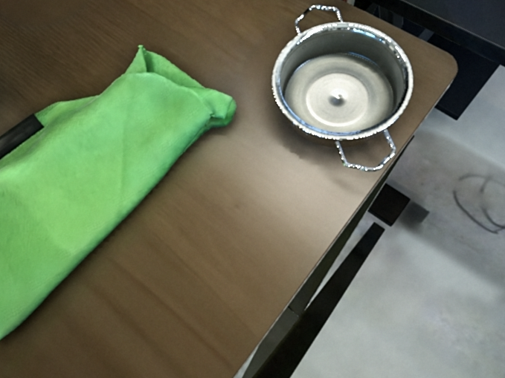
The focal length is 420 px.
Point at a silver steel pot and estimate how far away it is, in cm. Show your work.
Location: (323, 89)
Opposite edges: (279, 54), (398, 118)
Size in pixels = √((398 - 279)² + (118 - 54)²) = 135 px
Actual size ≈ 9.7 cm
Distance = focal length × actual size / size in pixels = 420 × 9.7 / 135 = 30.2 cm
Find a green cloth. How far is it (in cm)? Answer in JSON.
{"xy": [90, 145], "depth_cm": 31.1}
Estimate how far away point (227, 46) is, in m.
0.355
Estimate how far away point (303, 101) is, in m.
0.325
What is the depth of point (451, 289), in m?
0.911
